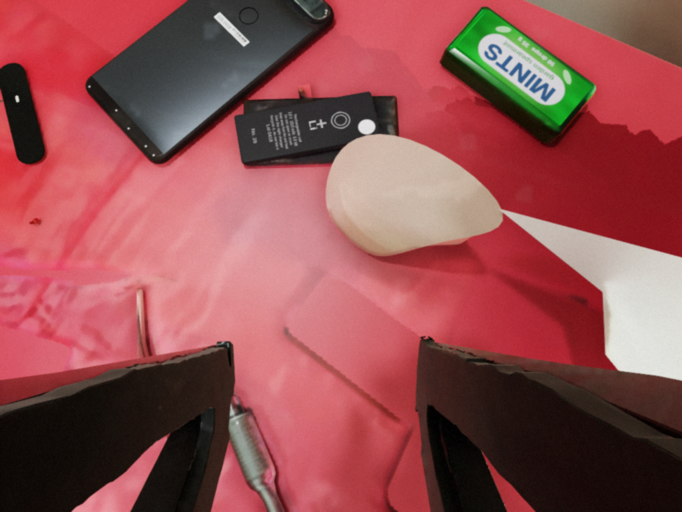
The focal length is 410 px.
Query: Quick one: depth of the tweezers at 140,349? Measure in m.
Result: 0.236 m
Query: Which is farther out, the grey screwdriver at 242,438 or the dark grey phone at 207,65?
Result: The dark grey phone
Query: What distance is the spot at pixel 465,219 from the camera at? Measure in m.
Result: 0.193 m
